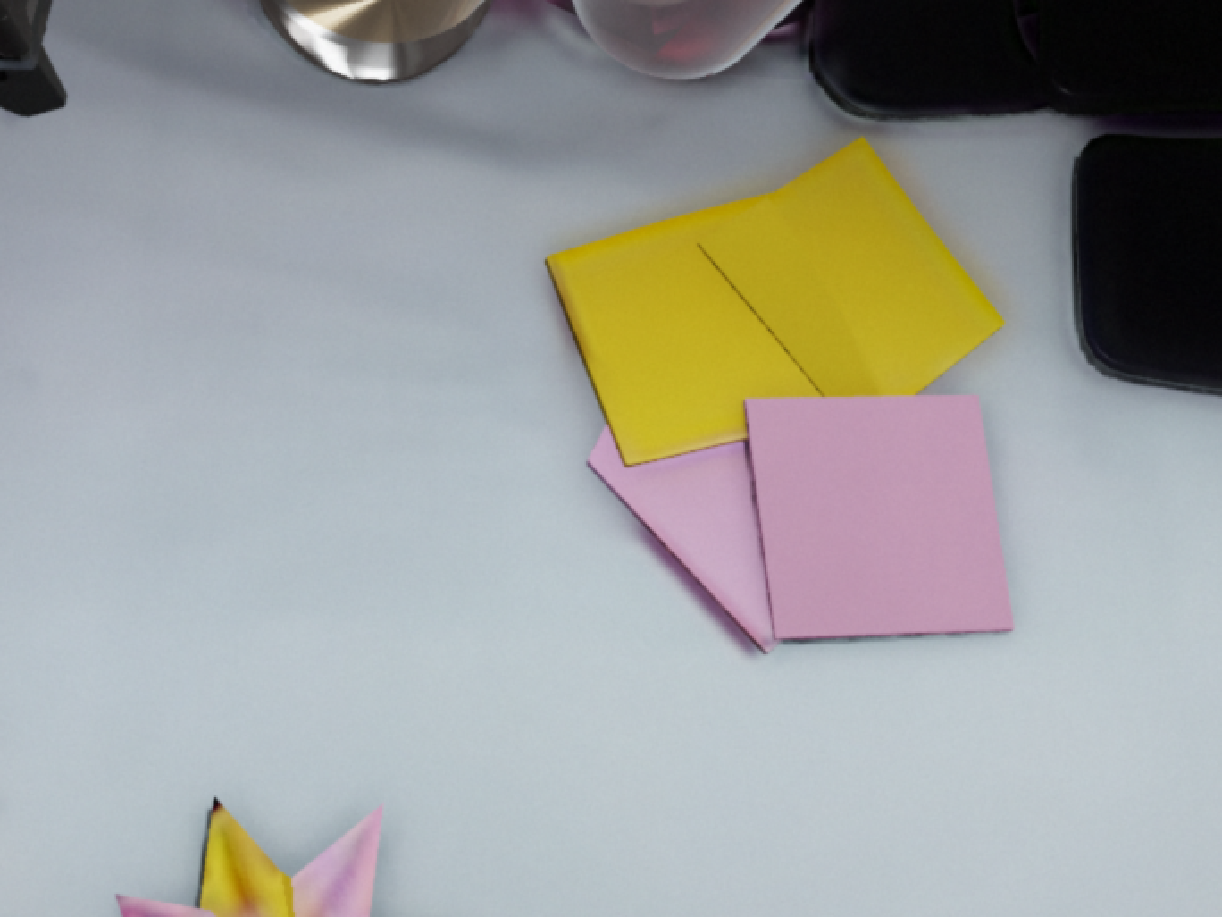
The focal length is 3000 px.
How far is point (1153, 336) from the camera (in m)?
0.90
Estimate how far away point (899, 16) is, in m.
0.94
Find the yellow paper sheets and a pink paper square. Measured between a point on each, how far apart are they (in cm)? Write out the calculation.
Yellow paper sheets: at (863, 201), depth ≈ 90.8 cm
Pink paper square: at (862, 524), depth ≈ 86.2 cm
Offset in the image plane ≈ 9.6 cm
Depth offset = 90.8 − 86.2 = 4.6 cm
Distance = √(offset in the image plane² + depth offset²) = √(9.6² + 4.6²) = 10.6 cm
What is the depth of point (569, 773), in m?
0.82
